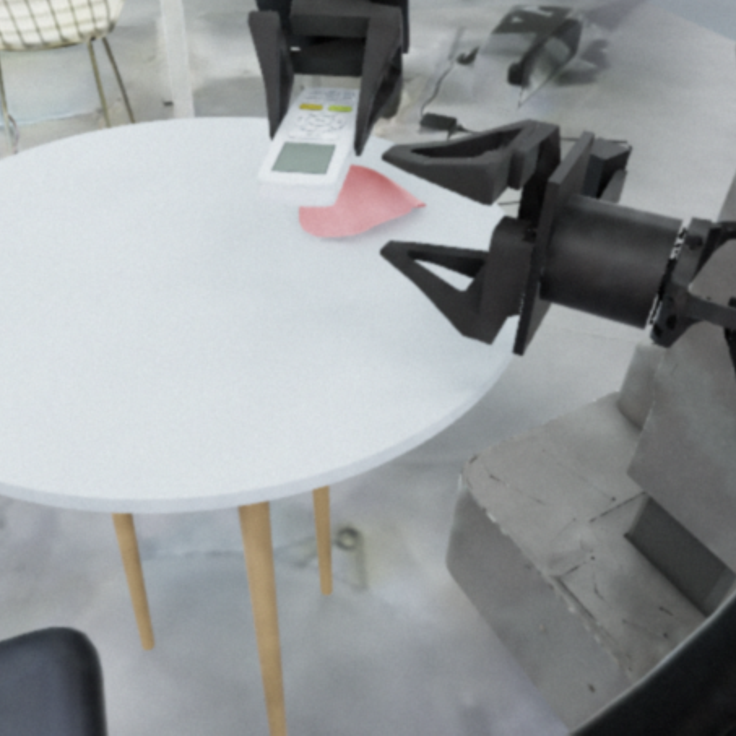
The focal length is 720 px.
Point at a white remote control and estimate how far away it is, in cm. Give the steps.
Pixel: (316, 148)
Opposite edges: (271, 142), (354, 150)
Apparent span = √((354 − 271)² + (150 − 142)²) = 83 px
Real span ≈ 5.2 cm
Distance from the camera = focal length × real span / apparent span = 720 × 5.2 / 83 = 45.1 cm
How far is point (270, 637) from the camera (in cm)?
66.4
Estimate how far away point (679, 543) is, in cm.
78.1
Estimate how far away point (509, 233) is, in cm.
35.3
